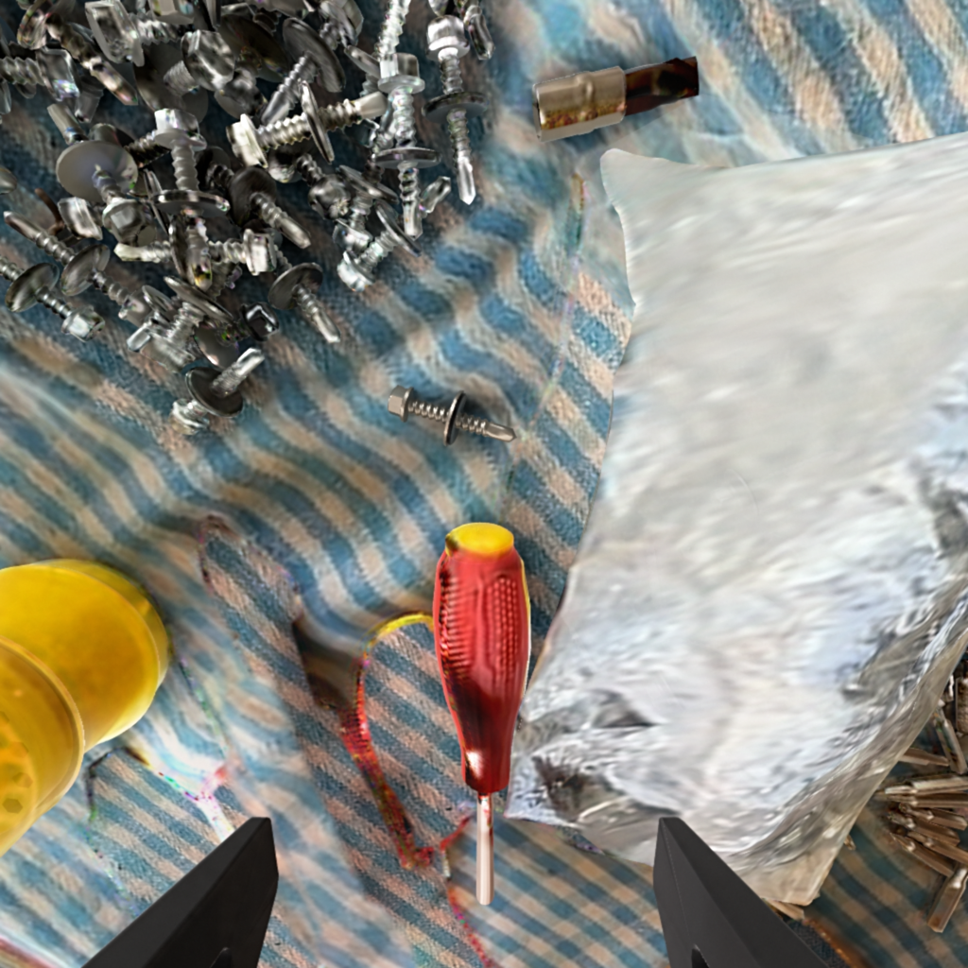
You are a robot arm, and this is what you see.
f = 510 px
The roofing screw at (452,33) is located 14.4 centimeters from the end effector's fingertips.
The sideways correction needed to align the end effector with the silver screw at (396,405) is 1.8 centimeters left.
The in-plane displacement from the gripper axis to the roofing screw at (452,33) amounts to 0.3 centimeters left and 13.4 centimeters up.
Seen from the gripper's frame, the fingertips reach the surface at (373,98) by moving 1.8 centimeters left, 12.2 centimeters up and 5.1 centimeters forward.
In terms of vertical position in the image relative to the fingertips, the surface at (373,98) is further up.
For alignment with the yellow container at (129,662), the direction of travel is left.
